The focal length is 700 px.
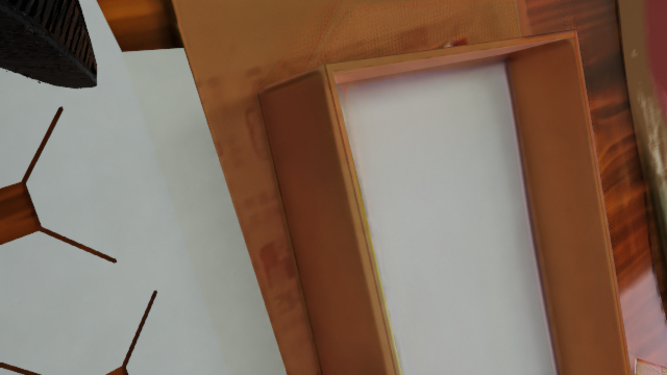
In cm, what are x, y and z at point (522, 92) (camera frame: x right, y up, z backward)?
(16.0, 8.1, -59.0)

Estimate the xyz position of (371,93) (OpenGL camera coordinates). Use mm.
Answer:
(27, 66, -487)

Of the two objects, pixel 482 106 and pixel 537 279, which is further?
pixel 537 279

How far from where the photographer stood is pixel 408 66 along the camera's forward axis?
0.464 metres

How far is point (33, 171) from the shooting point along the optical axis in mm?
346

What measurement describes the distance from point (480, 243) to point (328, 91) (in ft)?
0.750

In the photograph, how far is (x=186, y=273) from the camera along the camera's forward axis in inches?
15.60

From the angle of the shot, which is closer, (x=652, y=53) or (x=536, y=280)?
(x=536, y=280)

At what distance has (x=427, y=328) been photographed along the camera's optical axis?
0.514 metres

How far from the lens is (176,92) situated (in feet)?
1.290

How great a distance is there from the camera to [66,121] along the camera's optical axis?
357mm

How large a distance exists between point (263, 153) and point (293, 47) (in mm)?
73

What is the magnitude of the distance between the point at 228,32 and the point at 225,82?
30 millimetres

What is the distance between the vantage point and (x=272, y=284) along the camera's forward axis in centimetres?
42.9

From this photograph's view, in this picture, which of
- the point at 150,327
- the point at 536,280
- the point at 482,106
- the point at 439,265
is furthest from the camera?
the point at 536,280

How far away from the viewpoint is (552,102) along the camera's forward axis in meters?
0.576

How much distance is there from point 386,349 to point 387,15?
0.238m

